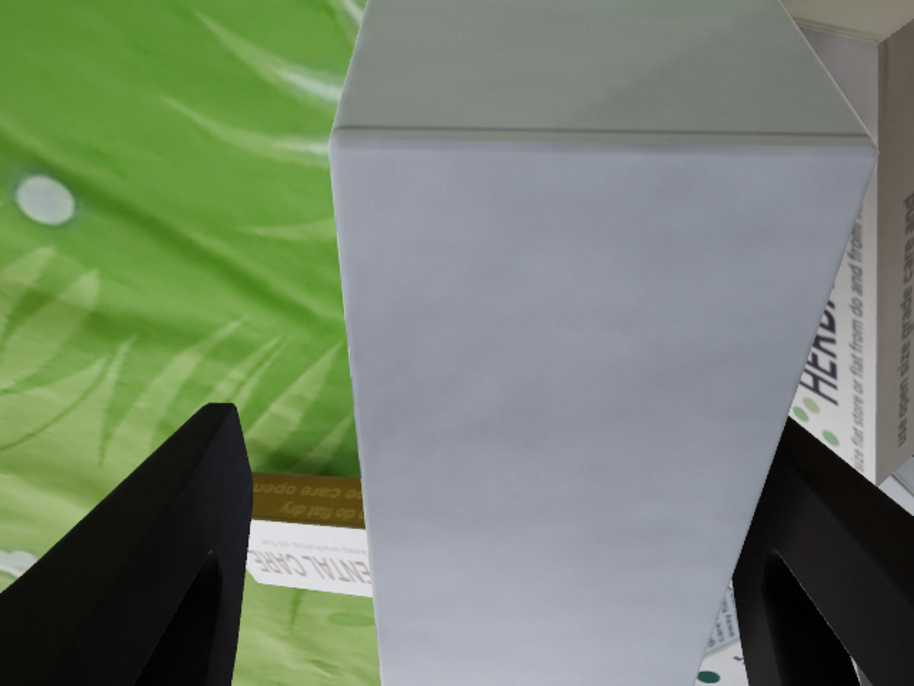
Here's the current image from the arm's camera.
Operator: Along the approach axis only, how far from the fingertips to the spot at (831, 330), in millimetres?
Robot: approx. 26 millimetres
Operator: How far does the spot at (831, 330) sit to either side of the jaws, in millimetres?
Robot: right 47 millimetres
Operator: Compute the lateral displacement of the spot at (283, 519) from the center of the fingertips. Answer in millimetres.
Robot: left 42 millimetres
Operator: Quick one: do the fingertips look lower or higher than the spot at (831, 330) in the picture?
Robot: lower
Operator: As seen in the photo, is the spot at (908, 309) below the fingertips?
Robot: no
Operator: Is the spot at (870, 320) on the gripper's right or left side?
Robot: right
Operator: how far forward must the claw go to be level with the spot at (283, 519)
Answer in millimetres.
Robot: approx. 60 millimetres
